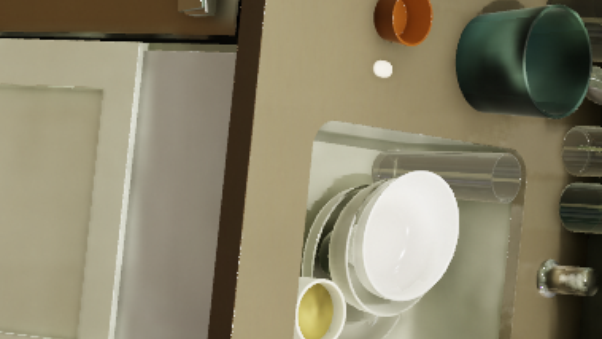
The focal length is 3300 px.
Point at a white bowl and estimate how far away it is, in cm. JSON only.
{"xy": [412, 260], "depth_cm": 411.3}
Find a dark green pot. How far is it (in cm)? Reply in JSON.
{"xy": [512, 72], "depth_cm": 388.9}
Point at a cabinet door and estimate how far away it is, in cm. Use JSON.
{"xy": [23, 258], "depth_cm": 402.5}
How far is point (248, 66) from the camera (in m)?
3.753
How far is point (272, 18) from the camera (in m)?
3.751
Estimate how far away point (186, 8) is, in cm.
381.8
